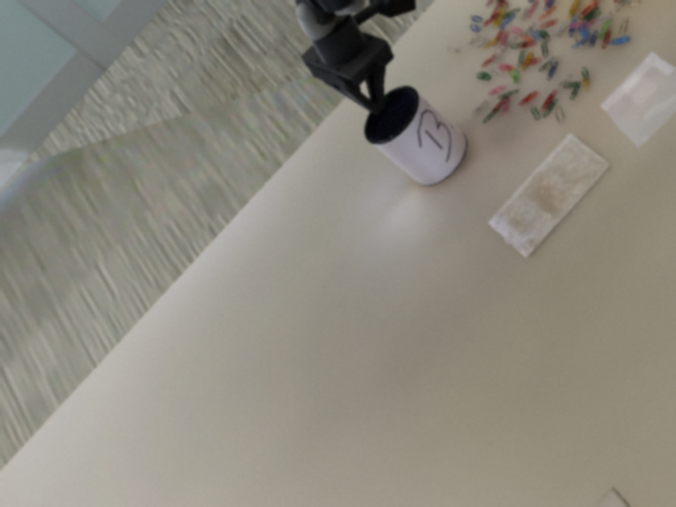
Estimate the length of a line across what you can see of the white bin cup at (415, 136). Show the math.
Real size ≈ 8.2 cm
Endpoints: (393, 161), (438, 112)
Size in pixels = sqrt((438 - 393)^2 + (161 - 112)^2) = 67 px
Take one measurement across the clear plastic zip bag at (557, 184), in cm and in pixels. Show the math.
Real size ≈ 14.4 cm
Endpoints: (505, 241), (590, 149)
Size in pixels = sqrt((590 - 505)^2 + (241 - 149)^2) = 125 px
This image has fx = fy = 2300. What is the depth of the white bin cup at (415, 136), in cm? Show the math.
Distance = focal length * real size / size in pixels = 2300 * 8.2 / 67 = 281.5 cm
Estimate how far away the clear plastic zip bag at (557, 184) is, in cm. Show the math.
Distance = focal length * real size / size in pixels = 2300 * 14.4 / 125 = 265.0 cm
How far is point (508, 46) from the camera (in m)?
2.885
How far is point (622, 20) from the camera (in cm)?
275.5
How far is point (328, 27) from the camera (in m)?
2.678
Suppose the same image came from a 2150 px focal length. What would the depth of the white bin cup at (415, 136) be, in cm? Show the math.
Distance = focal length * real size / size in pixels = 2150 * 8.2 / 67 = 263.1 cm
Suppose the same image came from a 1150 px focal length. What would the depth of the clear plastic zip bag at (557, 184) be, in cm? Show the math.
Distance = focal length * real size / size in pixels = 1150 * 14.4 / 125 = 132.5 cm
